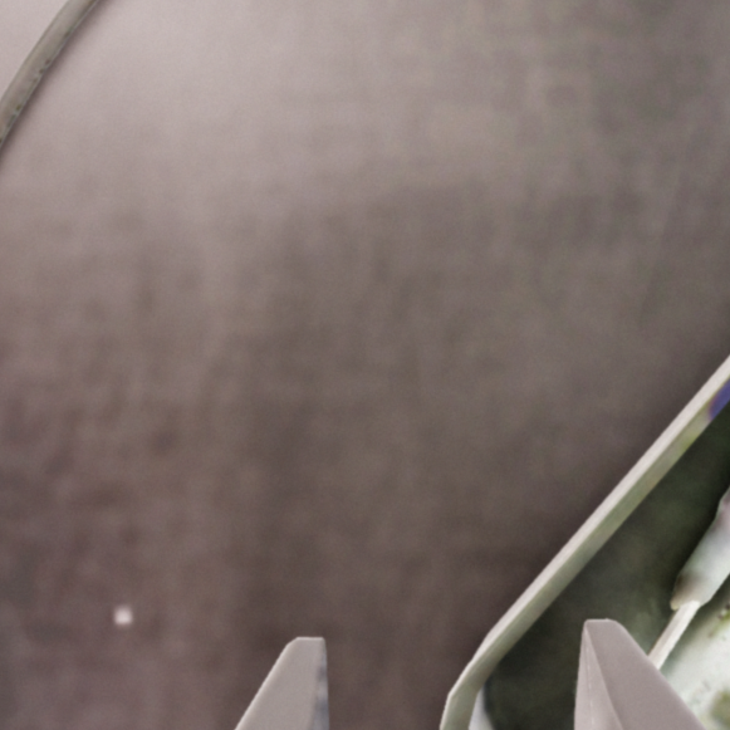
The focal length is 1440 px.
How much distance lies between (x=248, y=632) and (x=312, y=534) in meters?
0.017

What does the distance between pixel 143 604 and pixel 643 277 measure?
0.090 metres

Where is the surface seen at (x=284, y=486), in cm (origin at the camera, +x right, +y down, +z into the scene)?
(-1.2, 1.8, 21.6)

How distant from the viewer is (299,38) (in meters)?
0.224

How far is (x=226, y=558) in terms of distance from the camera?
215 millimetres

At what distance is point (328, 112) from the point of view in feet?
0.730

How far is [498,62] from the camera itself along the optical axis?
223 millimetres

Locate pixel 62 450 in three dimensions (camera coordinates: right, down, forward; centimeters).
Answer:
(-4.6, 1.3, 21.8)

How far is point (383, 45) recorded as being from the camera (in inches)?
8.80

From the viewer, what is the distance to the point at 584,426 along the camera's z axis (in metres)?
0.216

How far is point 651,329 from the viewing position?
0.218 meters

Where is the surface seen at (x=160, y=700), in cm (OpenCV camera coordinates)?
(-3.0, 4.9, 21.3)

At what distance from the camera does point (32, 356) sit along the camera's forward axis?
21.9 cm

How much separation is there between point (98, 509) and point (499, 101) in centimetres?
8.7

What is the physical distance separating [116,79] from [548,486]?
0.091 m

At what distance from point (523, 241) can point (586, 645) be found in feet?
0.336

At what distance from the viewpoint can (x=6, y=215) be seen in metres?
0.222

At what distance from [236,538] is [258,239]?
1.79 inches
